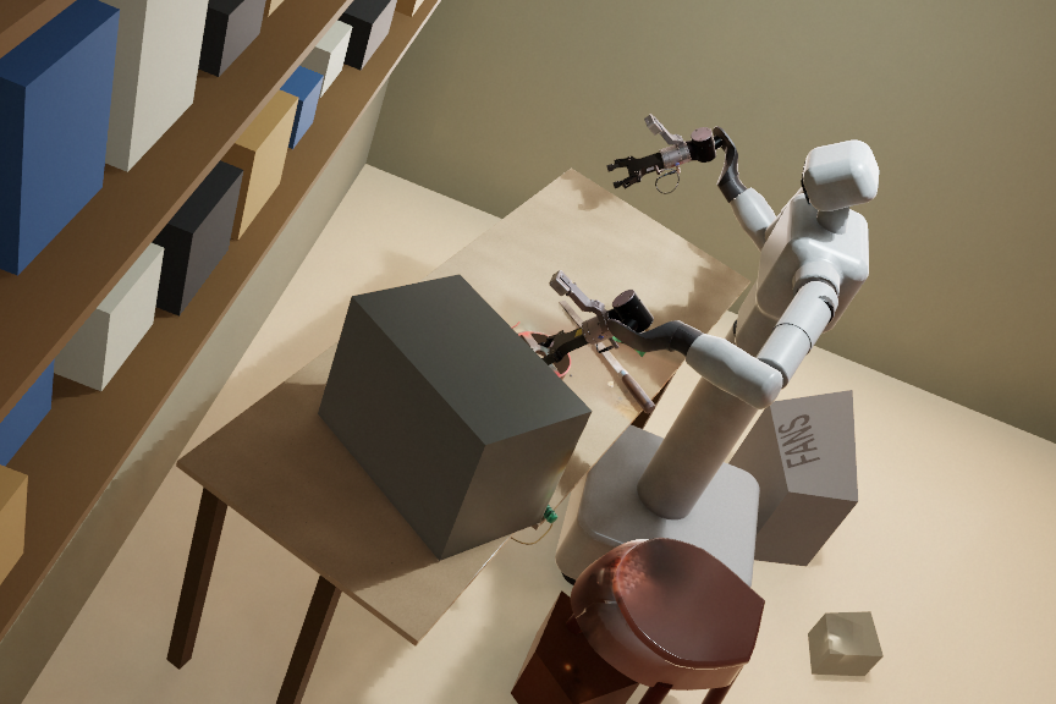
the reddish-brown stool at (715, 627) to the large dark grey box at (472, 399) straight line (m): 1.03
estimated width of the large dark grey box at (472, 399) (m): 0.57
far object the reddish-brown stool at (715, 627) vs the large dark grey box at (472, 399): reddish-brown stool
